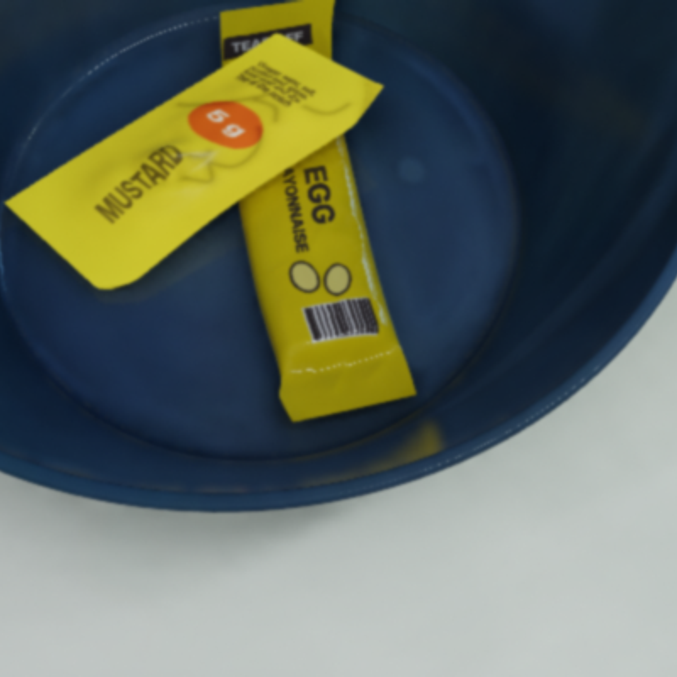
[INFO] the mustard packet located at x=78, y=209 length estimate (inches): 3
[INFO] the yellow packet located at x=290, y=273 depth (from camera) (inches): 9
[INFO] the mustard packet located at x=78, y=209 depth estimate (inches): 10
